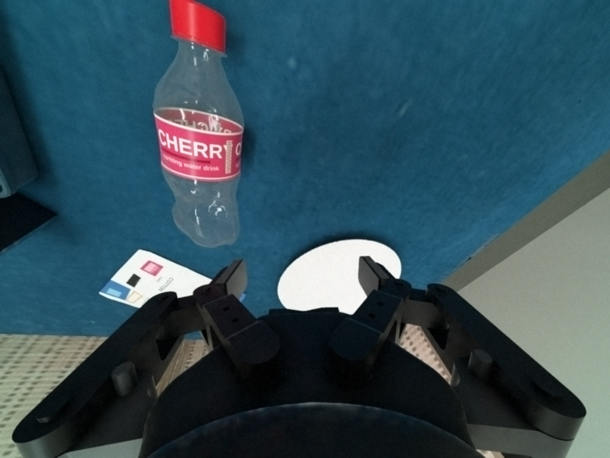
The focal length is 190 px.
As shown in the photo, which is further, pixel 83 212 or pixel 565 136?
pixel 565 136

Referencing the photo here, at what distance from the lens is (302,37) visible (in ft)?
0.49

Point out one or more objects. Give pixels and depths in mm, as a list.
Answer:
- clear plastic bottle [208,103]: 124 mm

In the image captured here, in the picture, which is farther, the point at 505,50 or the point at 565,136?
the point at 565,136

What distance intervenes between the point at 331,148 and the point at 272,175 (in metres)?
0.07

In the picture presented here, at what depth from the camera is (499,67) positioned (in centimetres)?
17.9

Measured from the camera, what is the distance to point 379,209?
26.1 centimetres

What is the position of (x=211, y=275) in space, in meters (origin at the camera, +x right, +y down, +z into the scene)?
(-0.144, 0.072, 0.298)

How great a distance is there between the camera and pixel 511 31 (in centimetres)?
16.4

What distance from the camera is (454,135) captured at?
0.21 metres

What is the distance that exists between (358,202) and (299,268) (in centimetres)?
12.9

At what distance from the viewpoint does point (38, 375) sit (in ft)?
1.47

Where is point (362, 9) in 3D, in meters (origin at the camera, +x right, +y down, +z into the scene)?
(0.043, -0.164, 0.144)

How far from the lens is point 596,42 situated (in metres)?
0.18

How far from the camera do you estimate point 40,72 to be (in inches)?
5.62

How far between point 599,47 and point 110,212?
514mm

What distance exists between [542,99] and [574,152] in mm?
113

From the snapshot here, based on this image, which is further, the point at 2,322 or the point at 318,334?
the point at 2,322
